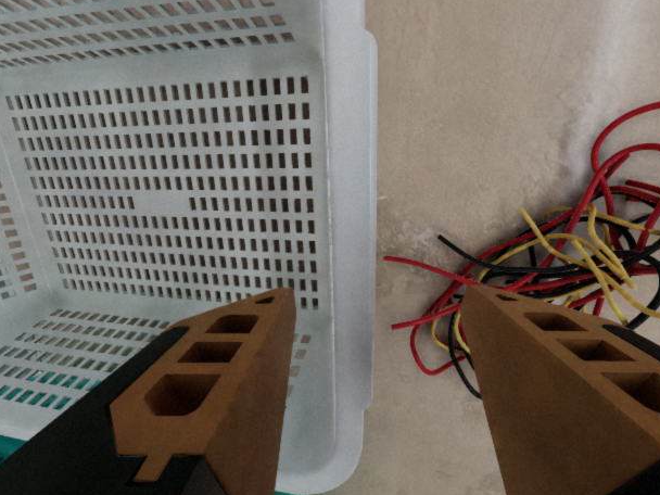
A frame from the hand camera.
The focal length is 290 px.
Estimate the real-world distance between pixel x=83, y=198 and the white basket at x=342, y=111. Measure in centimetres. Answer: ~27.9 centimetres.
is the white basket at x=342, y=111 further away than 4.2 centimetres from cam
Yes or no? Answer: Yes.
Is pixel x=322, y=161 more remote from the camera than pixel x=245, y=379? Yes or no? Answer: Yes.
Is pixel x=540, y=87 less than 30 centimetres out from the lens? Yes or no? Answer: Yes.
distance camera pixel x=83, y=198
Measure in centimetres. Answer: ~26.4 centimetres.
